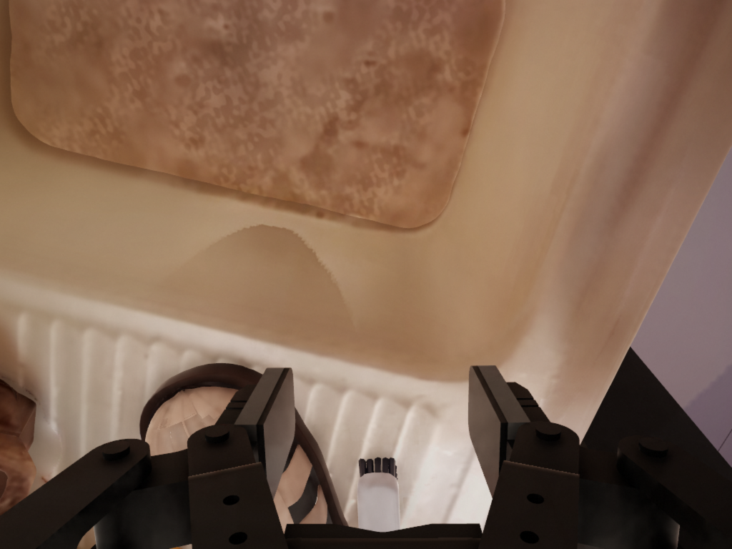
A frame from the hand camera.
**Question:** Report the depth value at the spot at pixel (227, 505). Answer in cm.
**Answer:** 8cm

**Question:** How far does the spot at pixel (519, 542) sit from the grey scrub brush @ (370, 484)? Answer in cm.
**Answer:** 26cm

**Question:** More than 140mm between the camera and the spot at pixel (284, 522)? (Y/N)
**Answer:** Y

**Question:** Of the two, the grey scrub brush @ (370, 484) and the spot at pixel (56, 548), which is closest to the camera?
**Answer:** the spot at pixel (56, 548)

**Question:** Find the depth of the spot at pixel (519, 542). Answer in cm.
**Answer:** 7cm

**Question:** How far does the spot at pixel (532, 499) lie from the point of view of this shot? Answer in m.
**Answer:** 0.08m

